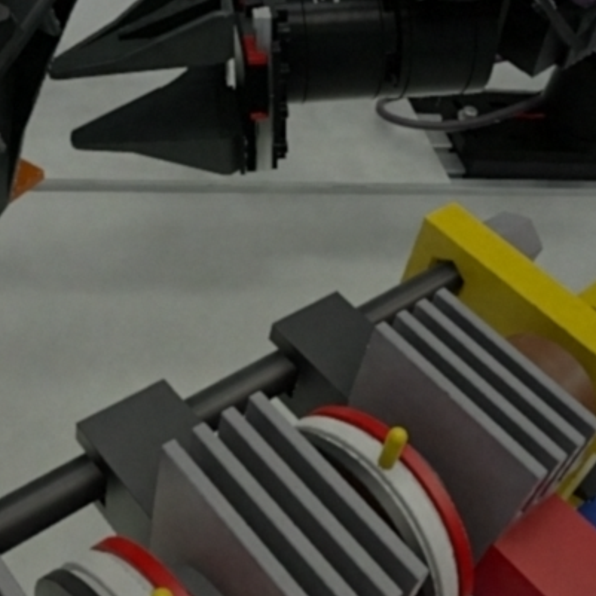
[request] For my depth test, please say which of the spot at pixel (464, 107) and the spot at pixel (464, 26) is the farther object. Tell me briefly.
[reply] The spot at pixel (464, 107), by depth.
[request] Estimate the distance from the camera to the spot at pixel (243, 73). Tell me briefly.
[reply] Its depth is about 0.386 m.
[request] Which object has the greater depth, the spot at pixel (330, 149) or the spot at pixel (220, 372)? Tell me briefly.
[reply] The spot at pixel (330, 149) is more distant.
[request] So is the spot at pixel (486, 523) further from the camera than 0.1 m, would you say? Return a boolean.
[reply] true
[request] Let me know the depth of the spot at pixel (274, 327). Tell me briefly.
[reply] I'd say 0.243 m.
